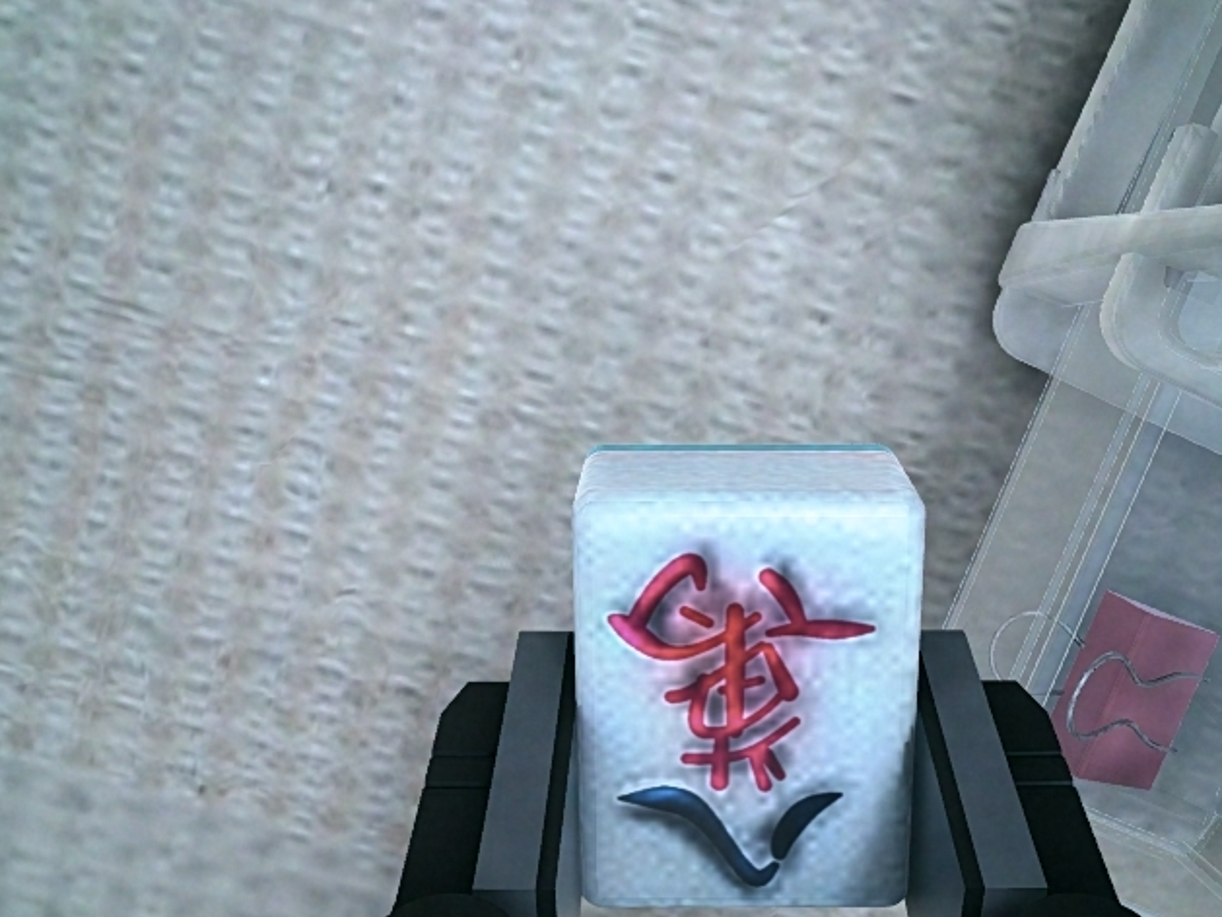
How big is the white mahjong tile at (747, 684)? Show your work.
True size ≈ 4.5 cm
Endpoints: (747, 445), (747, 907)
Size in pixels = 907 − 445 = 462 px
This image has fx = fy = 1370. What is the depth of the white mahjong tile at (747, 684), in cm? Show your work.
Depth = focal length × true size / size in pixels = 1370 × 4.5 / 462 = 13.3 cm
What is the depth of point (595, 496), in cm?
12.4
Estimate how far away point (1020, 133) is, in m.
0.242
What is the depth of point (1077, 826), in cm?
12.1
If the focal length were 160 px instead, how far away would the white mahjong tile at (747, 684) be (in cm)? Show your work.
Depth = focal length × true size / size in pixels = 160 × 4.5 / 462 = 1.6 cm
